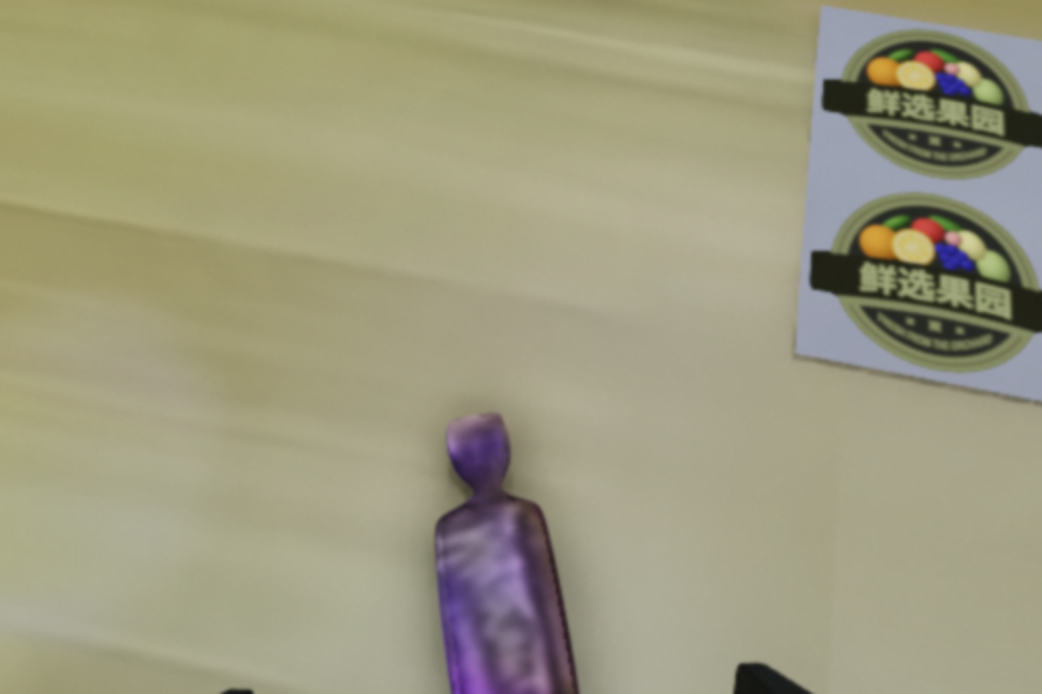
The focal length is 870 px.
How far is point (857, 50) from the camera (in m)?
0.230
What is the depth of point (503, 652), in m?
0.156
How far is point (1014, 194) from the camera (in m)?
0.212
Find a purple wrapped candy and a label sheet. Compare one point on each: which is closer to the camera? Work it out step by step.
Purple wrapped candy: at (526, 684), depth ≈ 15.4 cm
Label sheet: at (1014, 286), depth ≈ 20.1 cm
Depths: 15.4 < 20.1
Answer: purple wrapped candy
